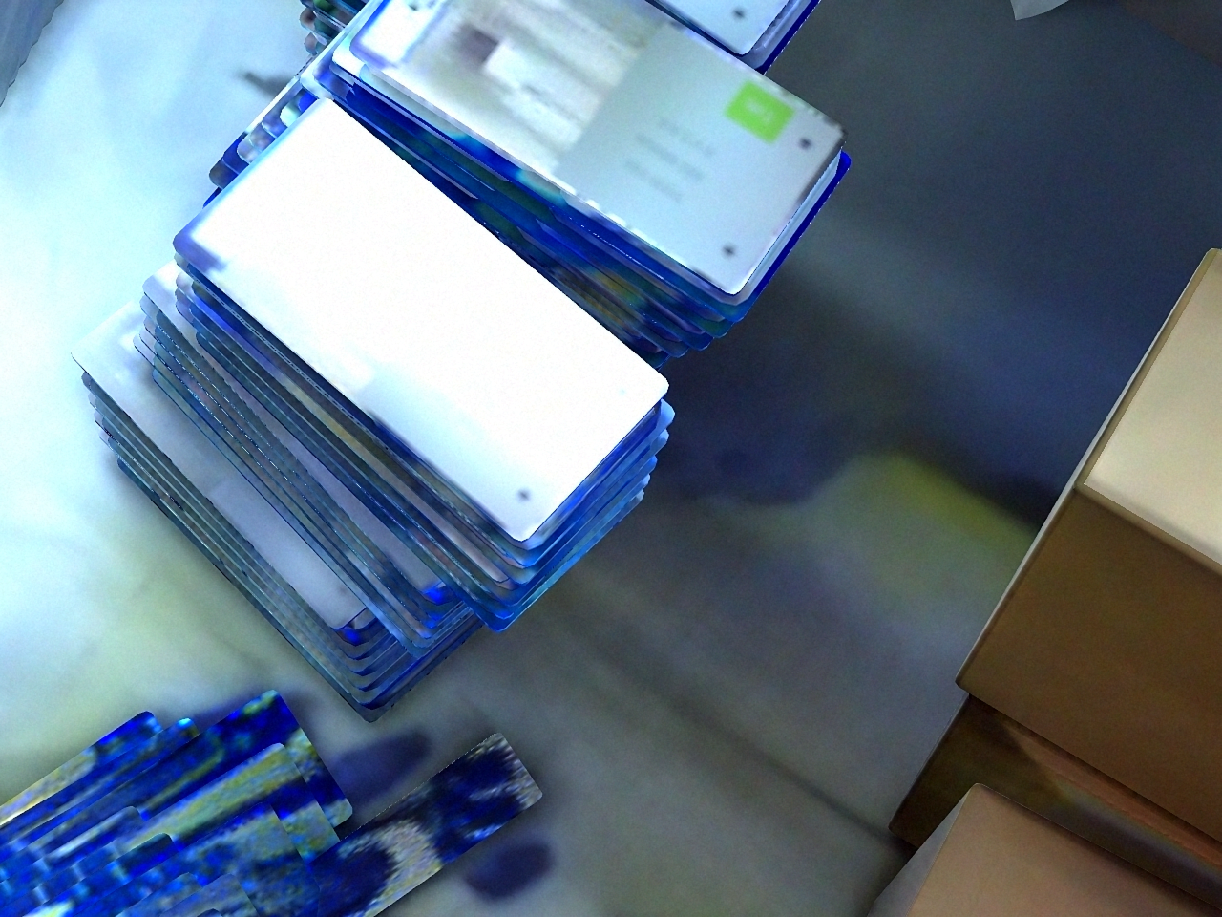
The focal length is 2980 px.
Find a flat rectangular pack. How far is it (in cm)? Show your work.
Location: (375, 303)
Endpoints: (247, 166), (597, 466)
Size in pixels = sqrt((597 - 247)^2 + (466 - 166)^2) = 461 px
Actual size: about 14.2 cm
Distance = focal length * actual size / size in pixels = 2980 * 14.2 / 461 = 91.8 cm
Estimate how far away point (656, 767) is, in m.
1.096
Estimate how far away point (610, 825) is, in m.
1.086
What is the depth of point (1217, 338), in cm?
80.4
